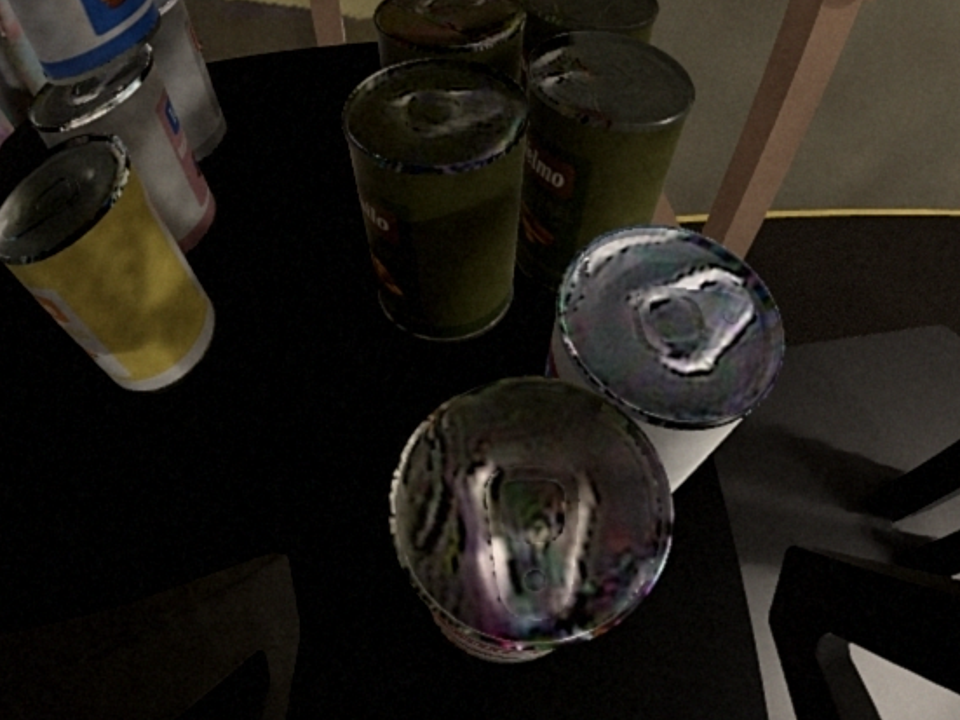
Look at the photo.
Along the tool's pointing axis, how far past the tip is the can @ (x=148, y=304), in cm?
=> Around 11.4 cm forward.
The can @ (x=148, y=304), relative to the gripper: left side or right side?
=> Confirmed: left.
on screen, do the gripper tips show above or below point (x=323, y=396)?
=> In the picture, the gripper tips are below point (x=323, y=396).
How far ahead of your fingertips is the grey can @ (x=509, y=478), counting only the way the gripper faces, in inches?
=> 1.4 in forward.
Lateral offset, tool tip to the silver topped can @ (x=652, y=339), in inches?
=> Just about 1.1 in right.
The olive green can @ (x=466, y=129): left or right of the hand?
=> I'd say left.
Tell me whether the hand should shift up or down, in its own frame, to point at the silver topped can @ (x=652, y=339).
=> Go up.
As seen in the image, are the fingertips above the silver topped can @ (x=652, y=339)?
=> No.
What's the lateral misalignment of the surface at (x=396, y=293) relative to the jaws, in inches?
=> 1.4 in left, approximately.
